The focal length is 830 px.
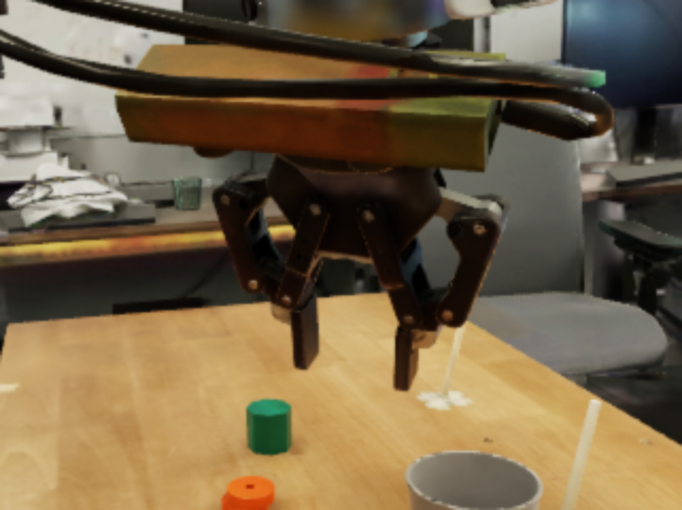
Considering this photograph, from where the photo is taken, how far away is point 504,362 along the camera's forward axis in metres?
0.961

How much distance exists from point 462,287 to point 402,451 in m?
0.379

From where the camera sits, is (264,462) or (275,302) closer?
(275,302)

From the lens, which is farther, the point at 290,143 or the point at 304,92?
the point at 290,143

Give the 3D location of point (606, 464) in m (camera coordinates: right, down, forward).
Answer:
(0.216, 0.174, 0.713)

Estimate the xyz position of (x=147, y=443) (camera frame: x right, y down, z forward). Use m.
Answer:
(-0.176, 0.172, 0.734)

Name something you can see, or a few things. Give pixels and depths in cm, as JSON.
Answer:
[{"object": "grey pot", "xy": [459, 491], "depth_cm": 59.8}, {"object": "beige rod", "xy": [581, 453], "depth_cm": 59.2}]

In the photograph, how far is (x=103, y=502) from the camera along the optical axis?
62.6cm

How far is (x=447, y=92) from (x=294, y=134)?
3.34 inches

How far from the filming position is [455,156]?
26.9 centimetres

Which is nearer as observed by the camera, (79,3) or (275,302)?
(79,3)

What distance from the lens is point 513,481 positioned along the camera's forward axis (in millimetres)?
581

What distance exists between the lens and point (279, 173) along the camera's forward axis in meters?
0.391

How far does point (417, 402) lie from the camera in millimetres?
839

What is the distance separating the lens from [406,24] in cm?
32.3

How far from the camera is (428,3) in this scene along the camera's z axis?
325 mm

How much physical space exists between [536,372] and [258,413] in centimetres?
35.5

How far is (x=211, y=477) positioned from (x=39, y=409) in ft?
0.797
